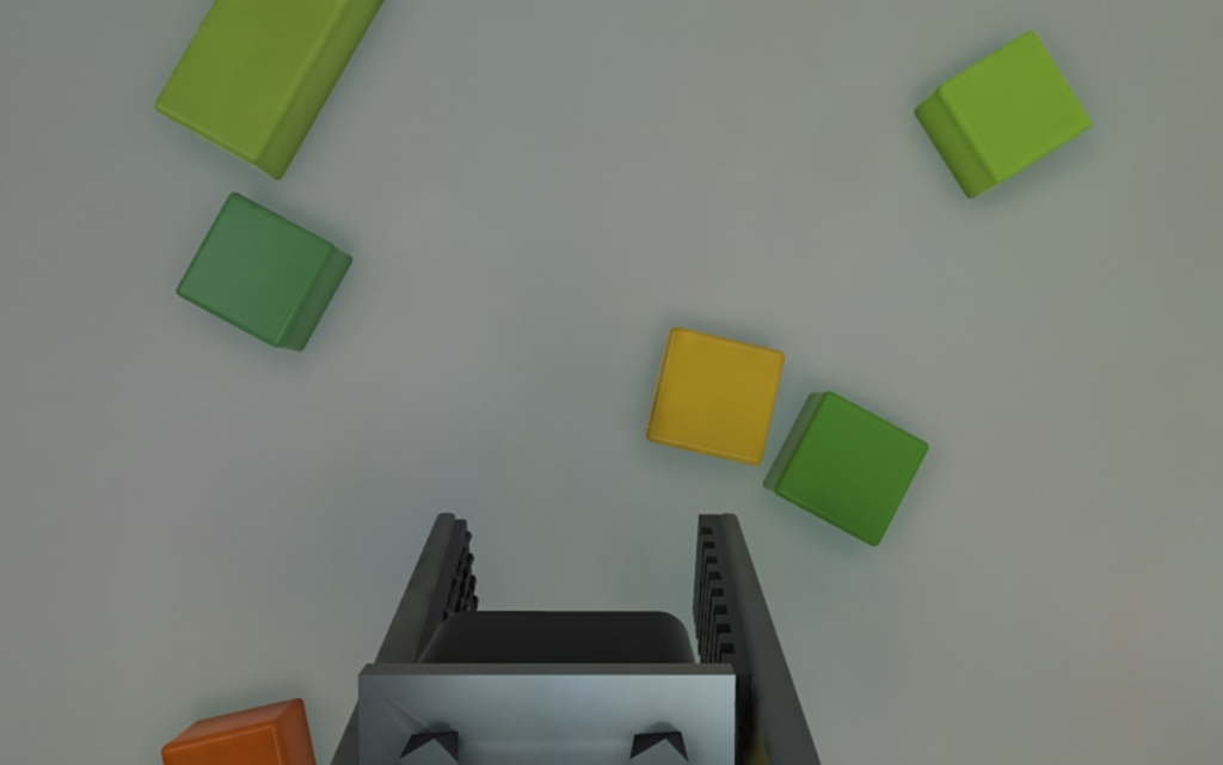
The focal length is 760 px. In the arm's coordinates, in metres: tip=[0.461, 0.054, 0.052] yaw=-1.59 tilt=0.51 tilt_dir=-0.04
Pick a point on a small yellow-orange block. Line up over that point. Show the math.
Small yellow-orange block: at (717, 403)
Spot straight below the gripper: (591, 523)
Gap right in the picture ≈ 0.030 m
Gap up in the picture ≈ 0.032 m
Picture right, in the arm's axes = (cos(yaw), sin(yaw)) = (cos(-1.59), sin(-1.59)) = (-0.019, -1.000)
Picture up, in the arm's axes = (-sin(yaw), cos(yaw)) = (1.000, -0.019)
Move = gap right · picture right + gap up · picture up = 0.030 · (-0.019, -1.000) + 0.032 · (1.000, -0.019) = (0.031, -0.031) m
Target = tip + move = (0.461, 0.054) + (0.031, -0.031) = (0.492, 0.023) m
Distance to move = √(0.031² + (-0.031)²) = 0.044 m
Lined up already (within 0.02 m)? 0.044 ≥ 0.02, so no
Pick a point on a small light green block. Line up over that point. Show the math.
Small light green block: at (973, 112)
Spot straight below the gripper: (591, 523)
Gap right in the picture ≈ 0.094 m
Gap up in the picture ≈ 0.103 m
Picture right, in the arm's axes = (cos(yaw), sin(yaw)) = (cos(-1.59), sin(-1.59)) = (-0.019, -1.000)
Picture up, in the arm's axes = (-sin(yaw), cos(yaw)) = (1.000, -0.019)
Move = gap right · picture right + gap up · picture up = 0.094 · (-0.019, -1.000) + 0.103 · (1.000, -0.019) = (0.101, -0.096) m
Target = tip + move = (0.461, 0.054) + (0.101, -0.096) = (0.562, -0.042) m
Distance to move = √(0.101² + (-0.096)²) = 0.139 m
Lined up already (within 0.02 m)? 0.139 ≥ 0.02, so no
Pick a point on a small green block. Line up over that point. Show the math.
Small green block: at (294, 279)
Spot straight below the gripper: (591, 523)
Gap right in the picture ≈ -0.072 m
Gap up in the picture ≈ 0.061 m
Picture right, in the arm's axes = (cos(yaw), sin(yaw)) = (cos(-1.59), sin(-1.59)) = (-0.019, -1.000)
Picture up, in the arm's axes = (-sin(yaw), cos(yaw)) = (1.000, -0.019)
Move = gap right · picture right + gap up · picture up = -0.072 · (-0.019, -1.000) + 0.061 · (1.000, -0.019) = (0.062, 0.071) m
Target = tip + move = (0.461, 0.054) + (0.062, 0.071) = (0.523, 0.125) m
Distance to move = √(0.062² + 0.071²) = 0.094 m
Lined up already (within 0.02 m)? 0.094 ≥ 0.02, so no
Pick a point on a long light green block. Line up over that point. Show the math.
Long light green block: at (225, 85)
Spot straight below the gripper: (591, 523)
Gap right in the picture ≈ -0.090 m
Gap up in the picture ≈ 0.108 m
Picture right, in the arm's axes = (cos(yaw), sin(yaw)) = (cos(-1.59), sin(-1.59)) = (-0.019, -1.000)
Picture up, in the arm's axes = (-sin(yaw), cos(yaw)) = (1.000, -0.019)
Move = gap right · picture right + gap up · picture up = -0.090 · (-0.019, -1.000) + 0.108 · (1.000, -0.019) = (0.110, 0.088) m
Target = tip + move = (0.461, 0.054) + (0.110, 0.088) = (0.571, 0.142) m
Distance to move = √(0.110² + 0.088²) = 0.141 m
Lined up already (within 0.02 m)? 0.141 ≥ 0.02, so no
